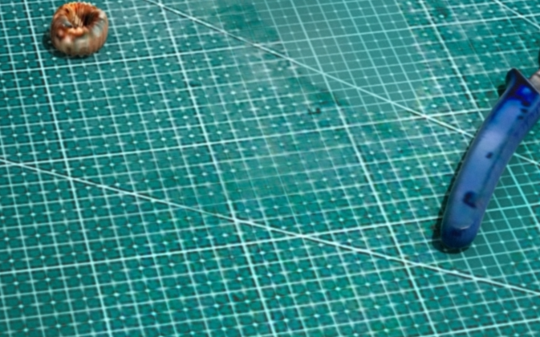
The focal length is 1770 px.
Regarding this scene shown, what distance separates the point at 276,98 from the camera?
0.631m

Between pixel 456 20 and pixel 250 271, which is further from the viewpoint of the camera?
pixel 456 20

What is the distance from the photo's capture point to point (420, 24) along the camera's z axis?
66.8cm

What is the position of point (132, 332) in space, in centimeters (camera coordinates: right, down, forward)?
(-4.2, 5.0, 54.4)

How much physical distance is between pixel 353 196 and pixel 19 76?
5.08 inches

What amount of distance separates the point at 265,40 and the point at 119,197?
101 mm

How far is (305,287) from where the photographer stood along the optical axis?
56.4cm

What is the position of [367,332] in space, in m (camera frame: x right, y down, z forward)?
(0.031, 0.051, 0.552)

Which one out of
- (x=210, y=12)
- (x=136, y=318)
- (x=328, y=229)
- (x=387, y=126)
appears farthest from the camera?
(x=210, y=12)

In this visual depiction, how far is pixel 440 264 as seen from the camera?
57.6cm

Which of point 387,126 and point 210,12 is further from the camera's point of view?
point 210,12

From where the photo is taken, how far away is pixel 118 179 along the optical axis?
59.4 centimetres

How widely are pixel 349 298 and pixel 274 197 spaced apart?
0.051 meters

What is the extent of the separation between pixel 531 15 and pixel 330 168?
122mm

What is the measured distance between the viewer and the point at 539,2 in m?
0.684

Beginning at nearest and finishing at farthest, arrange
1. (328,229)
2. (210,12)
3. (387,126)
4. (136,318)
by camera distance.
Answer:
(136,318)
(328,229)
(387,126)
(210,12)

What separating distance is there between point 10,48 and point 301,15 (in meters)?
0.110

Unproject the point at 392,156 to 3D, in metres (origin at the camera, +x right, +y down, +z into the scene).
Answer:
(0.043, -0.004, 0.613)

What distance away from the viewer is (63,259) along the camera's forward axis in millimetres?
564

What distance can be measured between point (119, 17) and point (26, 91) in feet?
0.181

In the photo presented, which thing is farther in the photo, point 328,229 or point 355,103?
point 355,103

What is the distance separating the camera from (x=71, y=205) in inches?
22.93

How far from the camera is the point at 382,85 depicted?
640 millimetres
